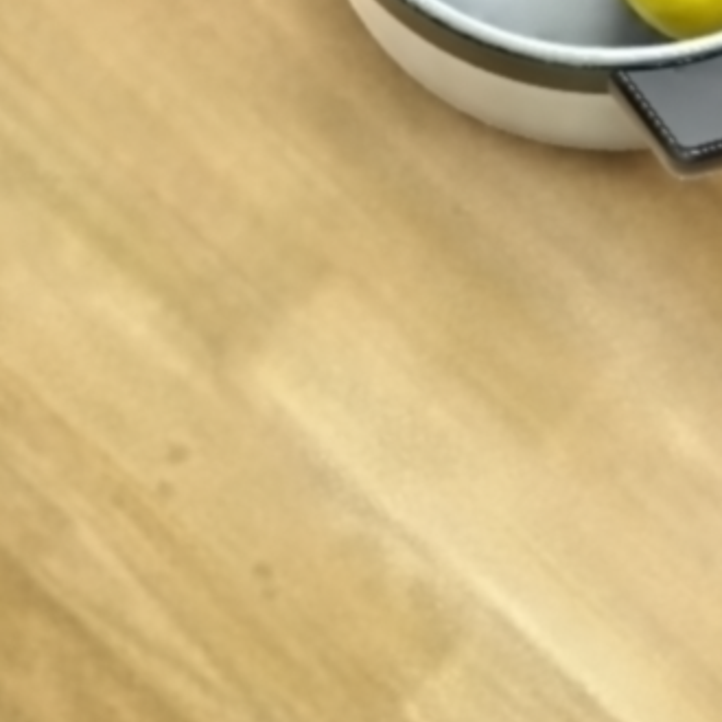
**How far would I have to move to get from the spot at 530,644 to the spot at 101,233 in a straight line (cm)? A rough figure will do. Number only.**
12

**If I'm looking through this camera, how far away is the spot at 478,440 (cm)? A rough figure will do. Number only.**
99

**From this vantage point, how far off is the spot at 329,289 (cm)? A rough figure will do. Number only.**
100

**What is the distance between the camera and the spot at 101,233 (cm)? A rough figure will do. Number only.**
100

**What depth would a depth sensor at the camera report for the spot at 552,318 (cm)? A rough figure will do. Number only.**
99

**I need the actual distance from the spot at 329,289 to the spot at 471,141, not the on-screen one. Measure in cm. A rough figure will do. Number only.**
4

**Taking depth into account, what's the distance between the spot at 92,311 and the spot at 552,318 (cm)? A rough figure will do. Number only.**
9

